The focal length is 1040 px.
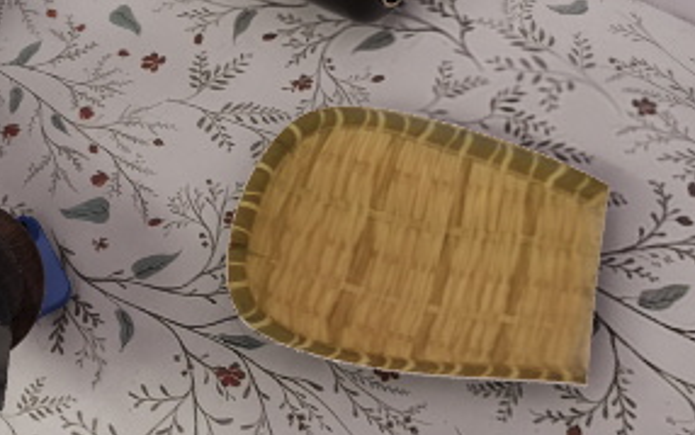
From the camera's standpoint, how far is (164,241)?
652mm

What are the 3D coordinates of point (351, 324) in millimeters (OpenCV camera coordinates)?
(1, 62, 604)

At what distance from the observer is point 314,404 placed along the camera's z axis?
0.599m

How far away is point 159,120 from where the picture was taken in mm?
699

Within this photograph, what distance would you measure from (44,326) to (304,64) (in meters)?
0.253

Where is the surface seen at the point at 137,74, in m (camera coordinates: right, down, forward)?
(-0.148, -0.101, 0.718)

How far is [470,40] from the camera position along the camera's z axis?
72.9 centimetres

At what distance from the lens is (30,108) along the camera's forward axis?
70.5 cm

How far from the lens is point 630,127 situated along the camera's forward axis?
27.25 inches

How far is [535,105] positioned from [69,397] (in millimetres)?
353

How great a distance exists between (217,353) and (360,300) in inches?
3.59

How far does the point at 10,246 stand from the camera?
546mm

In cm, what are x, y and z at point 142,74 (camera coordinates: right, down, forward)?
(-14.5, -10.1, 71.8)

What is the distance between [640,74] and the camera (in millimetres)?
713

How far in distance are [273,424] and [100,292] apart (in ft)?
0.455

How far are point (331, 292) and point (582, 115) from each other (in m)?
0.210

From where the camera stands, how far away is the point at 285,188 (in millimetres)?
641
